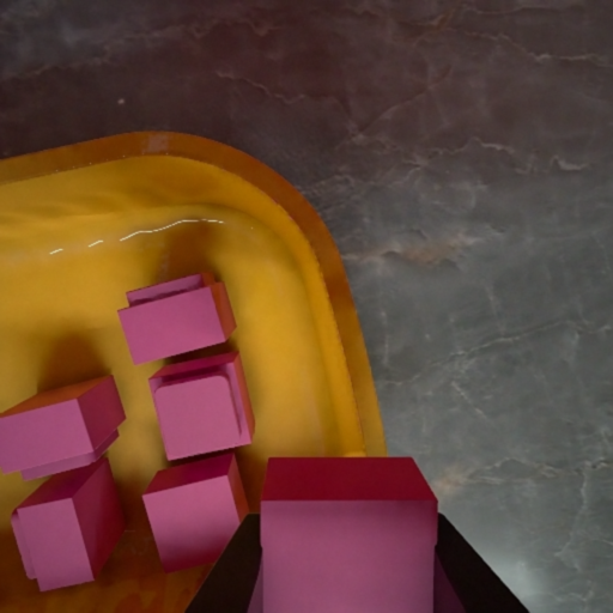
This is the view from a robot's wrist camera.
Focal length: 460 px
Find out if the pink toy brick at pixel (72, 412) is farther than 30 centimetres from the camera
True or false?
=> False.
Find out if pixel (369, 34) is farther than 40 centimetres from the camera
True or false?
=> False.
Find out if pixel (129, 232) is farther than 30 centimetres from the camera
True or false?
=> False.
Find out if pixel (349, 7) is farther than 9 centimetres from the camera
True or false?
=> True.
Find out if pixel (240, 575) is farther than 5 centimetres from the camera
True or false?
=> True.
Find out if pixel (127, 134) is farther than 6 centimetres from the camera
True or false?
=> True.
